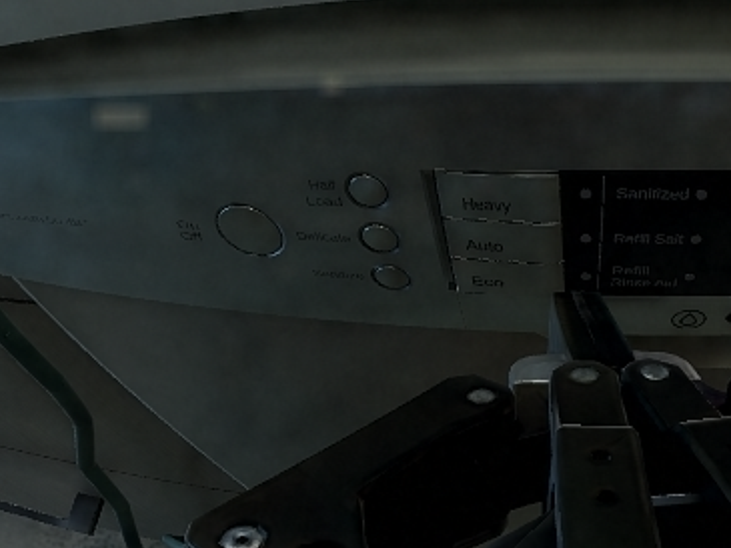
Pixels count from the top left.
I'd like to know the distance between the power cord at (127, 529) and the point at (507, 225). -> 10.0 inches.
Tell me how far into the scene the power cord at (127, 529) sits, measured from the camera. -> 13.4 inches.
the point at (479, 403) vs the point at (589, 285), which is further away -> The point at (589, 285).
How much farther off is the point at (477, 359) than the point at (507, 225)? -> 2.9 inches.
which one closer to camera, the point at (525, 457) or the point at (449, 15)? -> The point at (525, 457).
